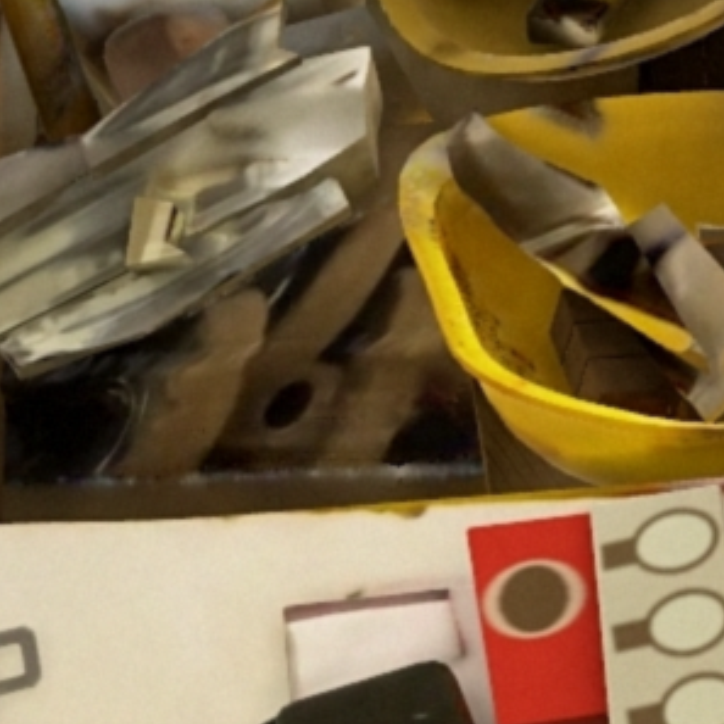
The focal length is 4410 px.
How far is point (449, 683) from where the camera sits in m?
1.56

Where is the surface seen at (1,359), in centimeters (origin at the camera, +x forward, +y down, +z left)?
(183.4, -0.1, 15.0)

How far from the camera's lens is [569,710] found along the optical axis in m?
1.54

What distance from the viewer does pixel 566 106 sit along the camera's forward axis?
183.7 cm

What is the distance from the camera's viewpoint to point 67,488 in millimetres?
1806

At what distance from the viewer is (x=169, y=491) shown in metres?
1.79

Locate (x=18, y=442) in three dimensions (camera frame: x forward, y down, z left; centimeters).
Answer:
(182.0, 3.3, 14.1)

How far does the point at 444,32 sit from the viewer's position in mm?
1908

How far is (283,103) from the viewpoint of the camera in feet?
6.00

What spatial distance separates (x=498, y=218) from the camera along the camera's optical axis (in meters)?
1.79

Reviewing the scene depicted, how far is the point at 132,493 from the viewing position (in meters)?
1.80

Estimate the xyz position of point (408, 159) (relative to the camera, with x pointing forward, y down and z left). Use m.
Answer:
(1.808, -0.083, -0.019)
